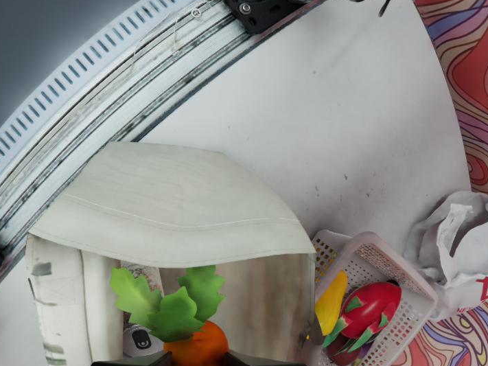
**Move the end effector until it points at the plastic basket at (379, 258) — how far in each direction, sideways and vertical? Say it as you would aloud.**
twenty-eight centimetres right, two centimetres up

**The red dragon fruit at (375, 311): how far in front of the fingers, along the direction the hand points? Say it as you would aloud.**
twenty-six centimetres

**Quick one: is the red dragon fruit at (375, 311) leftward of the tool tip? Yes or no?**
no

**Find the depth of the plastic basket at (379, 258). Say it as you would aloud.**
forty-one centimetres

